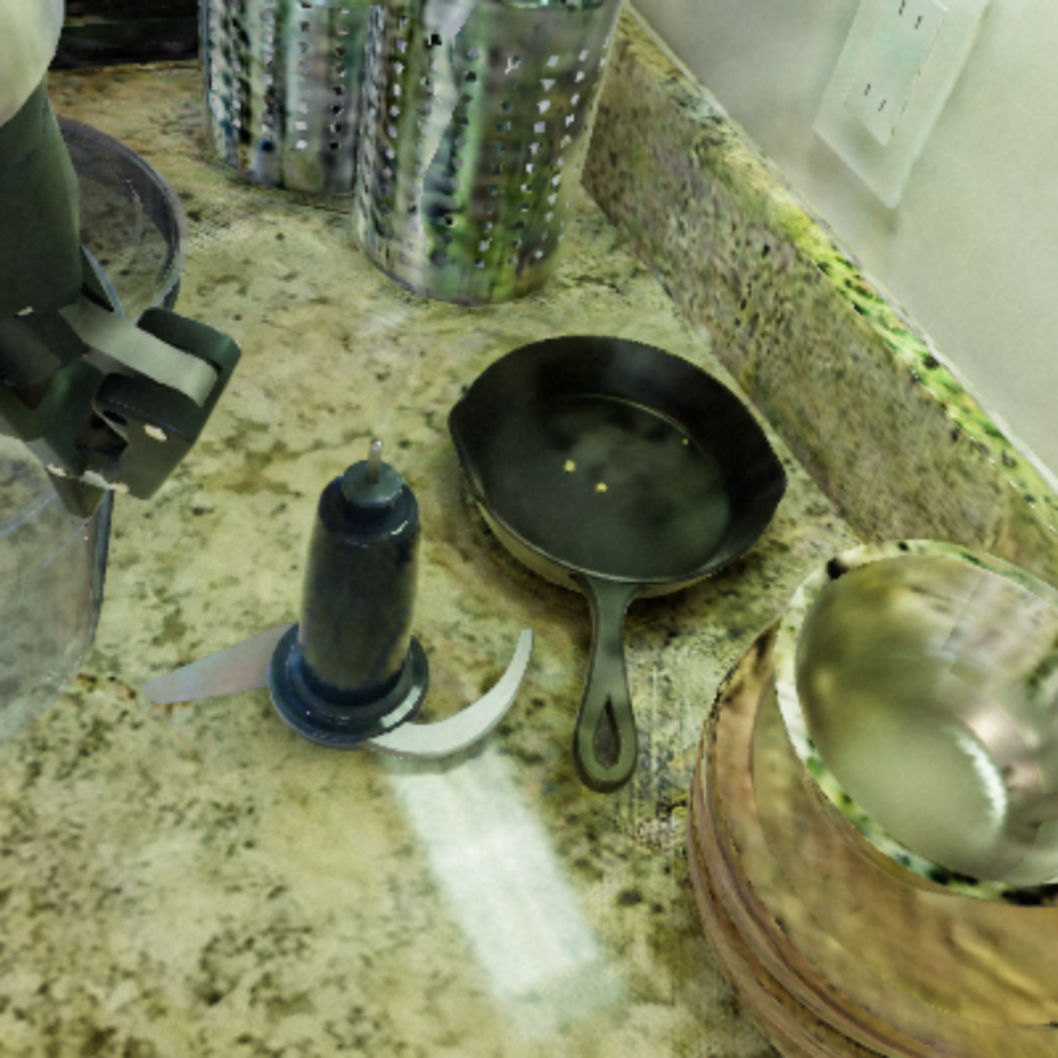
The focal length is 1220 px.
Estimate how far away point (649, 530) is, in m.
0.593
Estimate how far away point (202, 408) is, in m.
0.273
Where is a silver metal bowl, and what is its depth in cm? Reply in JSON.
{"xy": [916, 657], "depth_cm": 46.9}
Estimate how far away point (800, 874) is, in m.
0.416
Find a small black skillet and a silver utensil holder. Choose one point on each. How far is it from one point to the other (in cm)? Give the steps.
Small black skillet: pixel (583, 493), depth: about 59.9 cm
Silver utensil holder: pixel (554, 75), depth: about 57.0 cm
Gap in the image plane: about 19.5 cm
Depth gap = 59.9 - 57.0 = 2.9 cm
Straight-line distance = sqrt(gap in the image plane^2 + depth gap^2) = sqrt(19.5^2 + 2.9^2) = 19.7 cm
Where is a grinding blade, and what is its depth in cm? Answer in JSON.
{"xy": [358, 554], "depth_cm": 41.4}
